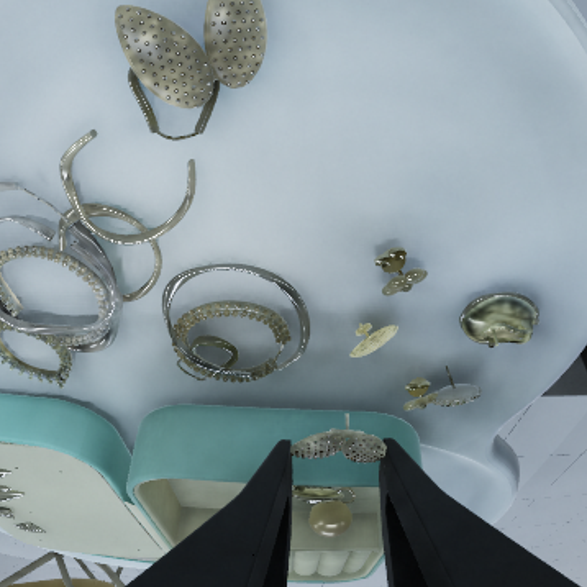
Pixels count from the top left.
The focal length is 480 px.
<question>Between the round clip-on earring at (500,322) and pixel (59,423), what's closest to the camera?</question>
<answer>the round clip-on earring at (500,322)</answer>
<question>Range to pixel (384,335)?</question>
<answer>12.8 cm</answer>
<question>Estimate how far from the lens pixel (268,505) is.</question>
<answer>8.2 cm</answer>
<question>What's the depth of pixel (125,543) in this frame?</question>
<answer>23.2 cm</answer>
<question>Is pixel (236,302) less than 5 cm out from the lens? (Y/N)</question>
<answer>N</answer>
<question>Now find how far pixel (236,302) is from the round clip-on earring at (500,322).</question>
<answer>7.2 cm</answer>
